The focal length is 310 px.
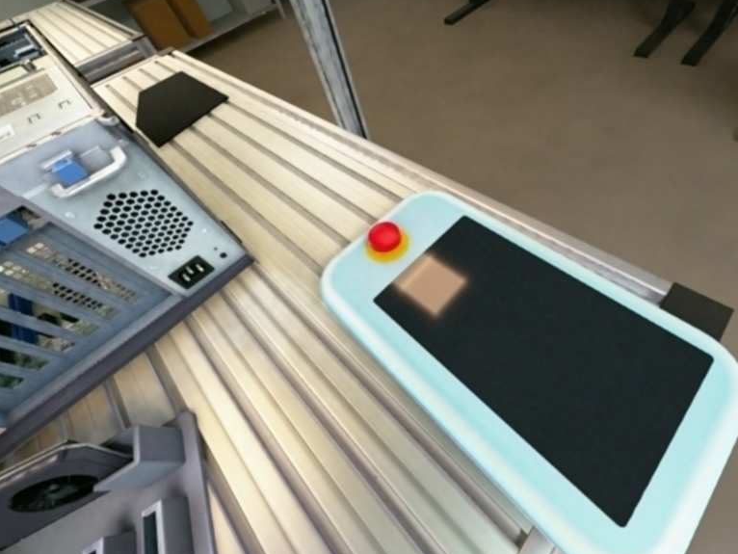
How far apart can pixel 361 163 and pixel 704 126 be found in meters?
1.592

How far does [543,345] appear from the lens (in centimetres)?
17.8

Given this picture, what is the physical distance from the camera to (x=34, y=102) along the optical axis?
0.271 metres

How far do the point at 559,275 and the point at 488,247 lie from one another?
54 mm

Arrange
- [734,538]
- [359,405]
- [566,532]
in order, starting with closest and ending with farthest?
1. [566,532]
2. [359,405]
3. [734,538]

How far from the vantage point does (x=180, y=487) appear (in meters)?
0.249

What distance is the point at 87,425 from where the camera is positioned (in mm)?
307

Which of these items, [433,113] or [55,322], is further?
[433,113]

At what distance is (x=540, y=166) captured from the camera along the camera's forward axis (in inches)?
45.55

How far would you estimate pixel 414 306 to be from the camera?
0.219 meters

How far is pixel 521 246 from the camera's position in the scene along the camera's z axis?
218 millimetres

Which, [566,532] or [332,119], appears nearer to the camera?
[566,532]

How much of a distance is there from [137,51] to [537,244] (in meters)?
1.279

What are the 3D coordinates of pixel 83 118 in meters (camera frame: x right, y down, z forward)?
(-0.182, -0.106, 0.231)

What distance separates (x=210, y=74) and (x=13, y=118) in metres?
0.578

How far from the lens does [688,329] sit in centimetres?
15.7

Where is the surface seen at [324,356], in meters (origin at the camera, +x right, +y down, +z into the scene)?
(-0.033, 0.066, 0.273)
